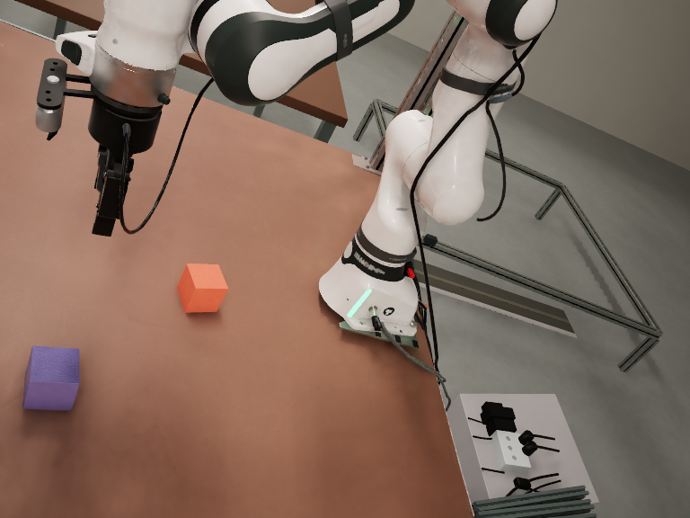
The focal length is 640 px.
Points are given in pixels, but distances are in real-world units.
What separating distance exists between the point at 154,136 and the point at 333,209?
34.01 inches

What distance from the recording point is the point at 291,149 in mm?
1736

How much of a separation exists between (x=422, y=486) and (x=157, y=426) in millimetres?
440

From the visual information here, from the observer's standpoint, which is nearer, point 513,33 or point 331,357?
point 513,33

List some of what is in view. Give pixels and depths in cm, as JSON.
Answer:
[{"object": "orange block", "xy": [208, 289], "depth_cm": 109.4}, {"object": "purple block", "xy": [46, 372], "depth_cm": 83.7}]

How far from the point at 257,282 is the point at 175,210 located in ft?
0.764

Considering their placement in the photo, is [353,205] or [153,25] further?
[353,205]

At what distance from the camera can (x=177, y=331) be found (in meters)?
1.073

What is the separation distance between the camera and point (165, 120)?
155.8cm

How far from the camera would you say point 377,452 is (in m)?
1.070

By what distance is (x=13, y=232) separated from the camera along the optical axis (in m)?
1.075

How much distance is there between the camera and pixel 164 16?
64.7cm

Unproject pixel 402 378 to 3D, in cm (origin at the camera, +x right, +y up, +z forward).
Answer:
(11.0, -22.9, 123.8)

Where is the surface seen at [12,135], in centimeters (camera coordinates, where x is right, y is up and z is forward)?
(-65.2, 24.2, 126.1)

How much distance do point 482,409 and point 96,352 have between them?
4.667ft

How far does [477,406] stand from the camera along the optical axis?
6.835ft

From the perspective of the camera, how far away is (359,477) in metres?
1.014

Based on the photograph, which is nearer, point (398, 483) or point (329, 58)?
point (329, 58)
